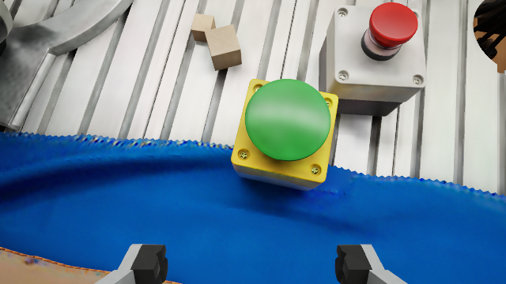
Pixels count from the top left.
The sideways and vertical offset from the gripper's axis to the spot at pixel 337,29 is 69 mm right and 91 mm up.
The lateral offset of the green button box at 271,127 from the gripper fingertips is 13 mm right.
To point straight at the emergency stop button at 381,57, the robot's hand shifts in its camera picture up.
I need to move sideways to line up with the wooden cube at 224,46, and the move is 26 mm left.
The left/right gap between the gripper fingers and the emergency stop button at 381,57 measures 100 mm right.
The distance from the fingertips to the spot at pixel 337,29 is 193 mm.
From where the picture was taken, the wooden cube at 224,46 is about 295 mm away.
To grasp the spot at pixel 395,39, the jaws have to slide right.
